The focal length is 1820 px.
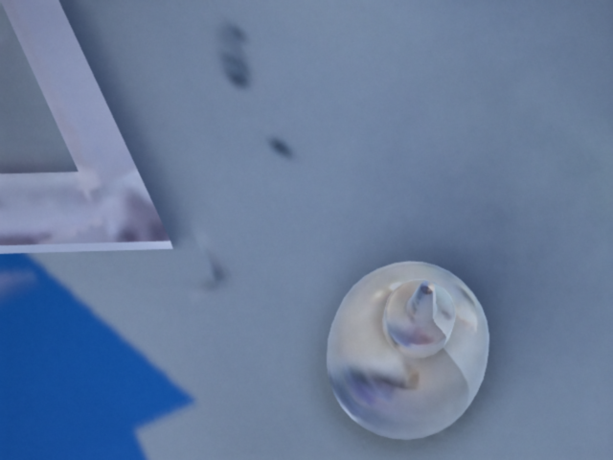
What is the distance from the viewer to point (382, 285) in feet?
1.432

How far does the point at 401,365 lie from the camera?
1.411 ft

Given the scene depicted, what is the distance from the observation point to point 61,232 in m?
0.489

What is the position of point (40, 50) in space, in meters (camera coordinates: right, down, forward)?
(-0.073, -0.049, 0.501)

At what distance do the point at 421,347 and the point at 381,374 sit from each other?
0.068 ft

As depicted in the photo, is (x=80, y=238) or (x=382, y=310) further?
(x=80, y=238)

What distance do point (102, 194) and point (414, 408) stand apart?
0.357ft

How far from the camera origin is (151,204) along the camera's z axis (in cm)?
49.0

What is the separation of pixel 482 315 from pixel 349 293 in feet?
0.109

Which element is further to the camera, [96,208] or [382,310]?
[96,208]

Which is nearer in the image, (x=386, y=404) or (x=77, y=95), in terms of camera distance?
(x=386, y=404)

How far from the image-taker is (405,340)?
0.415m

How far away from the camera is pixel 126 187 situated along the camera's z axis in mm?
492

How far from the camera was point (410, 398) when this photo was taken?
43.7cm

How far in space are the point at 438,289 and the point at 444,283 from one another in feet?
0.066

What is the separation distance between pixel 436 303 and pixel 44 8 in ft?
0.517

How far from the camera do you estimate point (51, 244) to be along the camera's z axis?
0.489m

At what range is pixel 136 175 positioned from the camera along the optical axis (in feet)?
1.616

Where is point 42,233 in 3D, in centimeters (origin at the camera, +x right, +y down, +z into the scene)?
(-7.1, 0.1, 48.9)

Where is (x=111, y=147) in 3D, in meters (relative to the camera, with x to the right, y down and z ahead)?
(-0.053, -0.022, 0.494)

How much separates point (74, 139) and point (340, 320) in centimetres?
9.9
